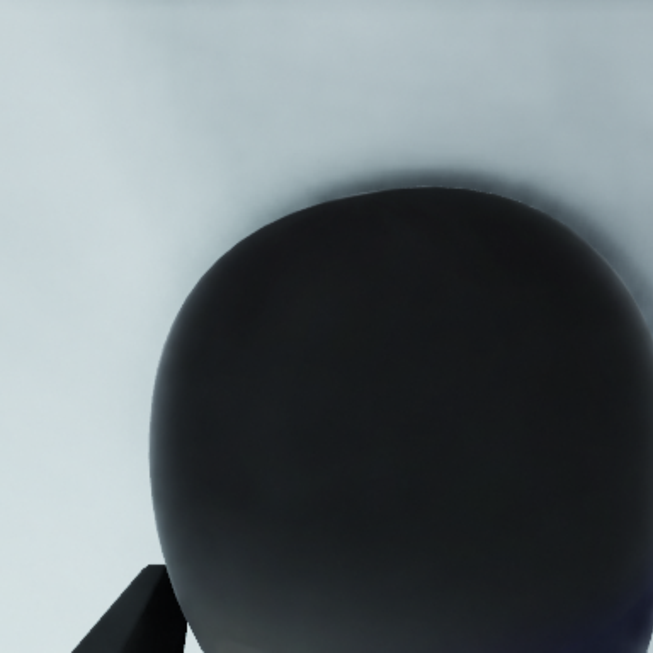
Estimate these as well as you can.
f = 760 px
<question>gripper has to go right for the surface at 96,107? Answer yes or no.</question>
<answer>no</answer>
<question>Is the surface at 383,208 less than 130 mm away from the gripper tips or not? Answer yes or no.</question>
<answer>yes</answer>
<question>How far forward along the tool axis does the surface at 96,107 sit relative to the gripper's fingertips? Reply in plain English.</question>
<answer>Counting only the direction the gripper points, the surface at 96,107 is ahead of the jaw tips by 16 mm.</answer>
